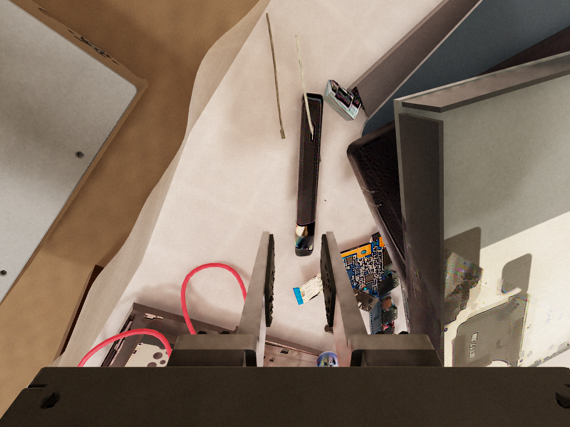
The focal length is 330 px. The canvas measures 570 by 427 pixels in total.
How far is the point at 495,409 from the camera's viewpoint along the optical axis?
0.088m

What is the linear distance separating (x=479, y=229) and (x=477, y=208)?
0.014 meters

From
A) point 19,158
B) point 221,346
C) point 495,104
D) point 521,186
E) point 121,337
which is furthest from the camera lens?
point 19,158

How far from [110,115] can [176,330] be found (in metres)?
0.444

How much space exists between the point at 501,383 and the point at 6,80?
0.646 meters

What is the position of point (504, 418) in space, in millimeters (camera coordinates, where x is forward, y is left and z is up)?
(86, -56, -52)

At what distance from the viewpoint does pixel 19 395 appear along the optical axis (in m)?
0.092

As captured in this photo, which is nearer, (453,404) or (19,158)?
(453,404)

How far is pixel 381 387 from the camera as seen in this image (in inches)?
3.67

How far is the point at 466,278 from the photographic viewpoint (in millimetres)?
188

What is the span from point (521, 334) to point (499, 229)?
100 millimetres

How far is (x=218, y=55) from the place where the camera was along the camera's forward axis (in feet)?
0.785

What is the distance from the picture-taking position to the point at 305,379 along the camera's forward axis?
0.095 meters

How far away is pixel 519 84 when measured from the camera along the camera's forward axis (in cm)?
12.0

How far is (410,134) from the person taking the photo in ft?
0.424

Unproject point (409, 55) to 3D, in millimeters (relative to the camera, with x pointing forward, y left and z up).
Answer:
(199, -77, 98)

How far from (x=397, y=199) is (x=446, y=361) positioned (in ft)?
0.371

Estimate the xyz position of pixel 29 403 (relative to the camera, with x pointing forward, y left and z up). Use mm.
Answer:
(90, 67, -50)

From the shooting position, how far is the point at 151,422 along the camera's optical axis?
0.281 feet

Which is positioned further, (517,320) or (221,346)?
(517,320)

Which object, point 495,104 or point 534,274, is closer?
point 495,104

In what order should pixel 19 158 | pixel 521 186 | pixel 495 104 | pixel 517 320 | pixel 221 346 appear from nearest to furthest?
pixel 221 346 → pixel 495 104 → pixel 521 186 → pixel 517 320 → pixel 19 158
